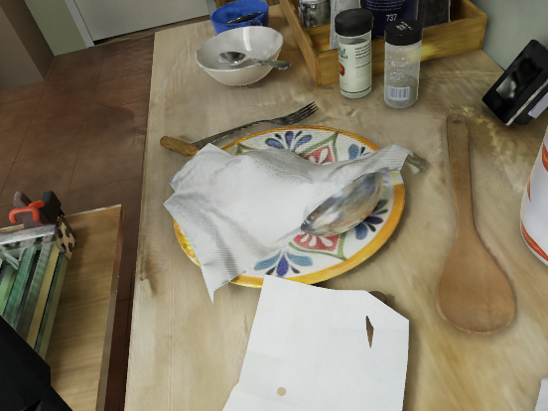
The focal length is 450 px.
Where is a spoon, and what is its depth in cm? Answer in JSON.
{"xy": [232, 61], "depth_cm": 75.1}
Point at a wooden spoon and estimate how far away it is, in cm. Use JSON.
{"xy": [480, 282], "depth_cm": 41.5}
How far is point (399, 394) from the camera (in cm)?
34.5
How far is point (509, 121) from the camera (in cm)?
55.1
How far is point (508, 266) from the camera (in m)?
0.431
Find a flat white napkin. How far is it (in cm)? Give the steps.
Location: (329, 408)
Edges: (248, 345), (403, 396)
Span in pixels = √((403 - 248)² + (396 - 345)²) = 163 px
Physical span ≈ 14.2 cm
Depth = focal length · physical span / span in pixels = 450 · 14.2 / 163 = 39.2 cm
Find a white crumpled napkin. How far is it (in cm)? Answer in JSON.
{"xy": [252, 194], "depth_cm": 50.1}
